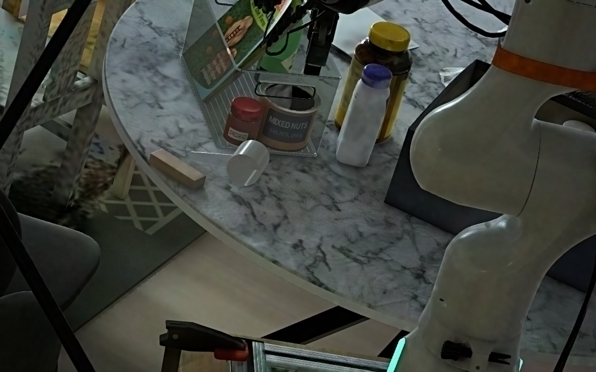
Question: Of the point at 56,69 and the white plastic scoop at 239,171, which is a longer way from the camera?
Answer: the point at 56,69

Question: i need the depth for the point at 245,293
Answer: approximately 4.32 m

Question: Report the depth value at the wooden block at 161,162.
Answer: approximately 3.14 m

